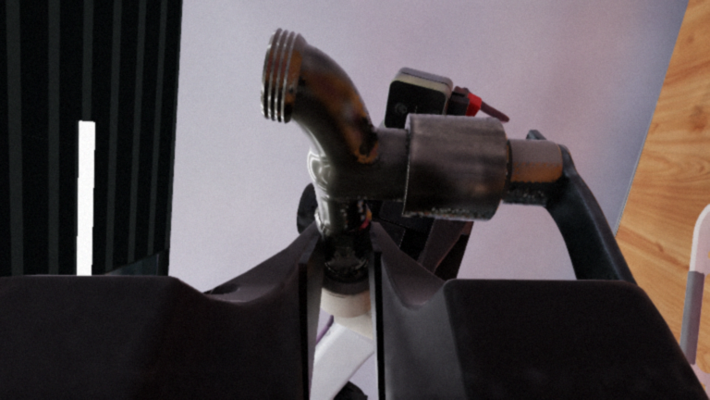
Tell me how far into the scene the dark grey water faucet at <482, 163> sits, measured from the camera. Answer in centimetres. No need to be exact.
8 centimetres
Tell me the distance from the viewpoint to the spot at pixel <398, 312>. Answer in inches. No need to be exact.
3 inches
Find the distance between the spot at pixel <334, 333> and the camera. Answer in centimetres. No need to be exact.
39 centimetres
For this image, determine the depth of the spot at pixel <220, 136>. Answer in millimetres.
799 millimetres
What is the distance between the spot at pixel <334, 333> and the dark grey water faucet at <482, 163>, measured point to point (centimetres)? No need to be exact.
35 centimetres
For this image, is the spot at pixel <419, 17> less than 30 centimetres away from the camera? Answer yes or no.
no
